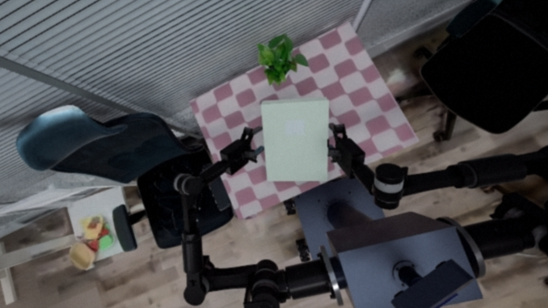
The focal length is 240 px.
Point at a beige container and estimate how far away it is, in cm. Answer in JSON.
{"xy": [79, 251], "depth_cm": 151.8}
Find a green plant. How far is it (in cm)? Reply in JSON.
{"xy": [276, 61], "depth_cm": 94.3}
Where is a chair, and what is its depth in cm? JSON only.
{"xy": [481, 78], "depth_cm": 122.2}
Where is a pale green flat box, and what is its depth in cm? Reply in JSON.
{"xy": [297, 138], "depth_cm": 90.0}
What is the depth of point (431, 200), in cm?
160.6
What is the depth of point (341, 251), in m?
0.670
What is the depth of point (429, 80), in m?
1.277
